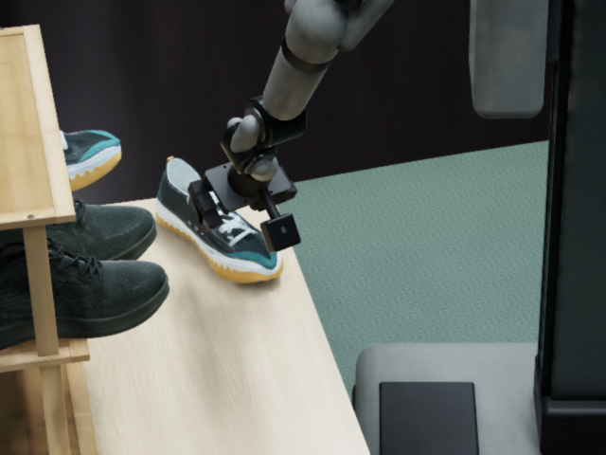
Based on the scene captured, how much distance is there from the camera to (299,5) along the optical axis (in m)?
2.21

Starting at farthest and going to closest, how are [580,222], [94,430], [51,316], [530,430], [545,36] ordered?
[530,430] > [580,222] > [545,36] > [94,430] > [51,316]

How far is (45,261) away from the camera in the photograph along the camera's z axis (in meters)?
2.09

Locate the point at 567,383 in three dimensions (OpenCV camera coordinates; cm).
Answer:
(39.1, 23.0, 284.8)

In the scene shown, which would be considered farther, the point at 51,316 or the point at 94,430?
the point at 94,430

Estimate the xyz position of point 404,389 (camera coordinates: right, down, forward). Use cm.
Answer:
(16.0, 25.3, 302.5)

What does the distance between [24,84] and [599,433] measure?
41.73 inches

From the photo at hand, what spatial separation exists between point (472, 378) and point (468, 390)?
0.04 meters

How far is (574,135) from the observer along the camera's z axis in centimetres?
262.1

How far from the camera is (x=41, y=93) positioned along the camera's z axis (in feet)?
7.52

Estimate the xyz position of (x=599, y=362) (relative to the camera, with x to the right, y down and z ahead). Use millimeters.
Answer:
(435, 198, 2826)

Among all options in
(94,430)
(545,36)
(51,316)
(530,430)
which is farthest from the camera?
(530,430)

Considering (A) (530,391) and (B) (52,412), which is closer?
(B) (52,412)

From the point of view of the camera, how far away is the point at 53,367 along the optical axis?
7.118 ft

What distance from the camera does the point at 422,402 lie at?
299.6 centimetres

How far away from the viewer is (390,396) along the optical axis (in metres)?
3.01

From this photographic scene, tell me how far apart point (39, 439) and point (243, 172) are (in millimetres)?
423

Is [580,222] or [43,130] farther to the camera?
[580,222]

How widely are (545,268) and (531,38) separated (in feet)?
1.39

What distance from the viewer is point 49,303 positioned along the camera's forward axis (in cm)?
212.4

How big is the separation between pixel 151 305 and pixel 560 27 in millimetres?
738

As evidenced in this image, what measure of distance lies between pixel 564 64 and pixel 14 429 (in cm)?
86.9

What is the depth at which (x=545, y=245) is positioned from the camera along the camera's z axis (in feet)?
9.22
